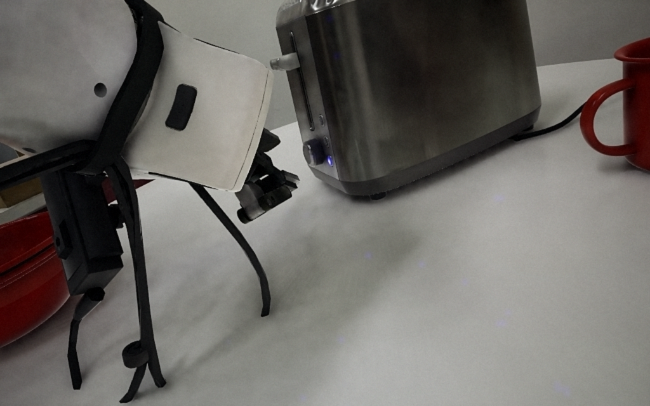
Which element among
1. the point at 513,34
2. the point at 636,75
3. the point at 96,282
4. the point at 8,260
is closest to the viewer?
the point at 96,282

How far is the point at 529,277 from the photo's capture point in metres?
0.229

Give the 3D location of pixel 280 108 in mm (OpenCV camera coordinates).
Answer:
(-116, -247, 1071)

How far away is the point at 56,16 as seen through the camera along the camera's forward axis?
147 mm

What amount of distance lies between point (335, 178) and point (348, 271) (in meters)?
0.128

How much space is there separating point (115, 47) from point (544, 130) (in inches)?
15.35

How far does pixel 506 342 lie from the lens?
0.193 metres

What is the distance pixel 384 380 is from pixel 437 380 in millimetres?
25

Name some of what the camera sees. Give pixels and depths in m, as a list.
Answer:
- toaster power cord (558,125): 0.411 m

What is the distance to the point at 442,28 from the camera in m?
0.341

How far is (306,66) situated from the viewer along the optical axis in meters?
0.365

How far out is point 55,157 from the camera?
0.168 m

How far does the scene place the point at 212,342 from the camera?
0.255 meters

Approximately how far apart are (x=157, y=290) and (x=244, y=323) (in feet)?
0.380

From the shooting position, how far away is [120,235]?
1.634 feet

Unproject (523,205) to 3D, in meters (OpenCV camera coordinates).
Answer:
(0.146, 0.002, 0.301)

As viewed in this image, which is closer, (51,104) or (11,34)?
(11,34)

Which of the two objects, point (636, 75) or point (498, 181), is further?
point (498, 181)
